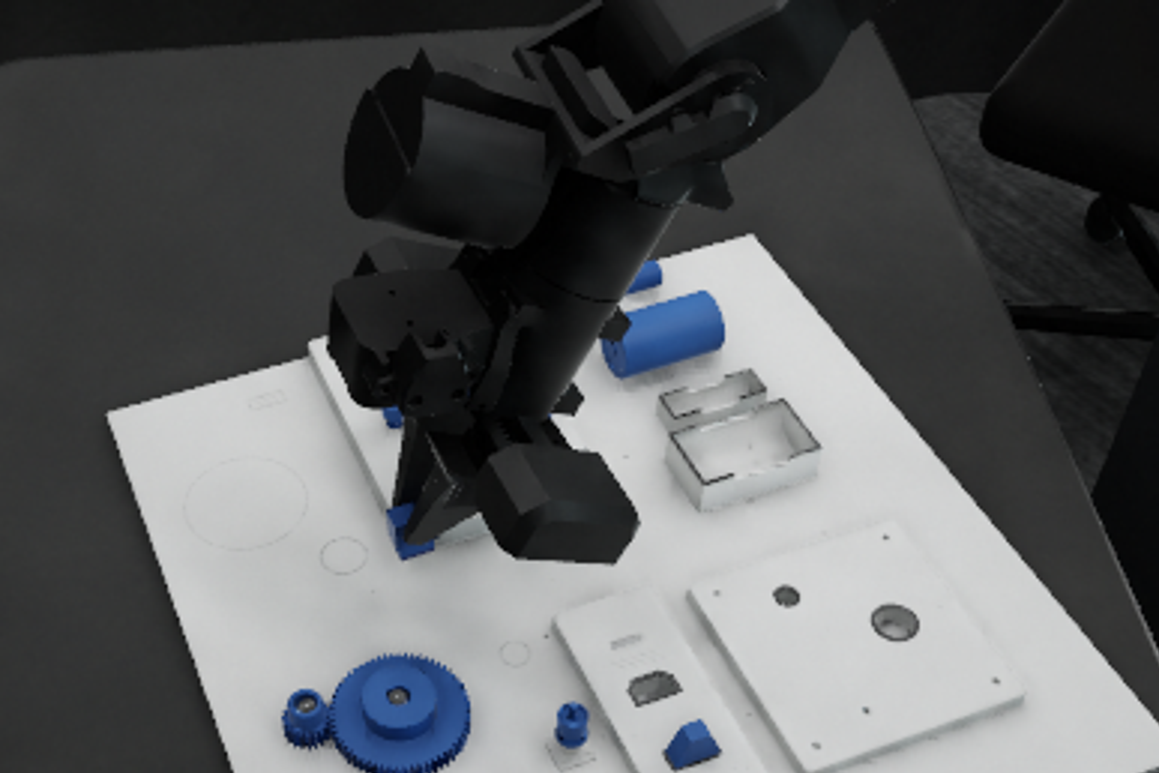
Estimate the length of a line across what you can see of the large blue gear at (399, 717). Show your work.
Physical size ≈ 6.2 cm
Edges: (329, 717), (470, 717)
Apparent size = 470 − 329 = 141 px
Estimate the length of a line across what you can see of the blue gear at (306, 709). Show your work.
Physical size ≈ 2.5 cm
Edges: (306, 689), (306, 746)
Apparent size = 746 − 689 = 57 px
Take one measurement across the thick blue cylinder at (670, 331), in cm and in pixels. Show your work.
Physical size ≈ 6.5 cm
Edges: (602, 352), (721, 316)
Apparent size = √((721 − 602)² + (352 − 316)²) = 124 px
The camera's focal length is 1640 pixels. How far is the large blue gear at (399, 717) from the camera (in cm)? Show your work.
Depth = focal length × physical size ÷ apparent size = 1640 × 6.2 ÷ 141 = 72.1 cm
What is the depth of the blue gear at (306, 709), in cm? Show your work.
Depth = focal length × physical size ÷ apparent size = 1640 × 2.5 ÷ 57 = 71.9 cm
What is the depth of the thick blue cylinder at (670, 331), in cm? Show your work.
Depth = focal length × physical size ÷ apparent size = 1640 × 6.5 ÷ 124 = 86.0 cm
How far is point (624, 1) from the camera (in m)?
0.611
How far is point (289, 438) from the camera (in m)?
0.849
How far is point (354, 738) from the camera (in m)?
0.711
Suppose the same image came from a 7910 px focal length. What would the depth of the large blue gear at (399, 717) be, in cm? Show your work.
Depth = focal length × physical size ÷ apparent size = 7910 × 6.2 ÷ 141 = 347.8 cm
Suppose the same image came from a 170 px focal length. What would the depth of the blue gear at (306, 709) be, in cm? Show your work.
Depth = focal length × physical size ÷ apparent size = 170 × 2.5 ÷ 57 = 7.5 cm
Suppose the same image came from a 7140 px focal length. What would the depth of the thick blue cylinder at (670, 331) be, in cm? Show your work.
Depth = focal length × physical size ÷ apparent size = 7140 × 6.5 ÷ 124 = 374.3 cm
